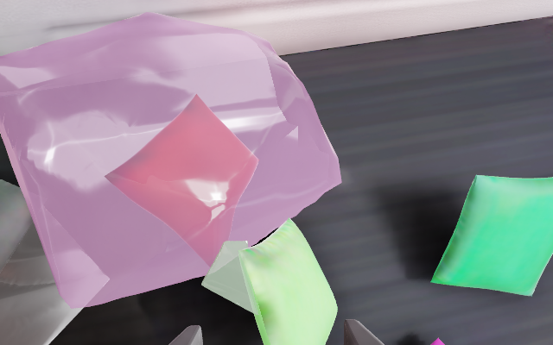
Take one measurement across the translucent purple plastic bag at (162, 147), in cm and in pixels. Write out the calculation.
Actual size ≈ 12.0 cm
Opposite edges: (21, 190), (312, 102)
Apparent size = √((312 - 21)² + (190 - 102)²) = 304 px
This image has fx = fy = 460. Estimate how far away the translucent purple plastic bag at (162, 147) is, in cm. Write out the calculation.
Distance = focal length · actual size / apparent size = 460 · 12.0 / 304 = 18.2 cm
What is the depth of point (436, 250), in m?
0.220
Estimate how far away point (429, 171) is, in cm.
23.1
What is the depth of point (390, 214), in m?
0.222
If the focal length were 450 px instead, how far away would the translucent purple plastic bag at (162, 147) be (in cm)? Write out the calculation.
Distance = focal length · actual size / apparent size = 450 · 12.0 / 304 = 17.8 cm
